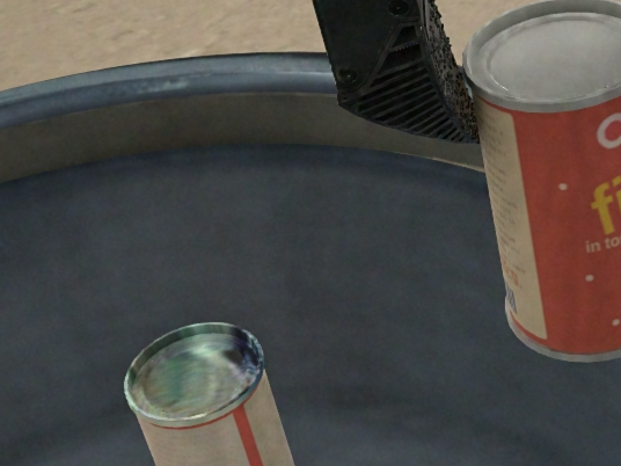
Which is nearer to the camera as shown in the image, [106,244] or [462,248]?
[462,248]

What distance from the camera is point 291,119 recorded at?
1.950 ft

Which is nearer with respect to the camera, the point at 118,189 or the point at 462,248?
the point at 462,248

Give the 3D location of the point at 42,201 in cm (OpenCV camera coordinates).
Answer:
(-10.8, -1.3, 62.3)

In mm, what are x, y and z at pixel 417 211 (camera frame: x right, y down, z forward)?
(41, -8, 583)

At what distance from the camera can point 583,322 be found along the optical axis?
41.1cm

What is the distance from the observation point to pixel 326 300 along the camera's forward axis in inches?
24.68

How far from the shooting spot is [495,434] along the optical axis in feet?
2.001

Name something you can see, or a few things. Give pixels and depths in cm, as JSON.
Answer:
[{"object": "small can", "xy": [584, 231], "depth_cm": 39.1}]

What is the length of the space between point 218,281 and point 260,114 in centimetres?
8.0

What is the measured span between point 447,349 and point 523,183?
0.744 feet

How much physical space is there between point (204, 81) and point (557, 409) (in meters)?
0.188

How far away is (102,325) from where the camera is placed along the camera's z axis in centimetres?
65.0

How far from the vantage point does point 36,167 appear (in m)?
0.620

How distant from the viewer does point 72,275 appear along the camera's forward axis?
639mm

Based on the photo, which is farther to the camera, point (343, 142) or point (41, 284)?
point (41, 284)

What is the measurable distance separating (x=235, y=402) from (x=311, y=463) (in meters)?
0.101

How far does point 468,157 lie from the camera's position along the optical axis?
0.560 m
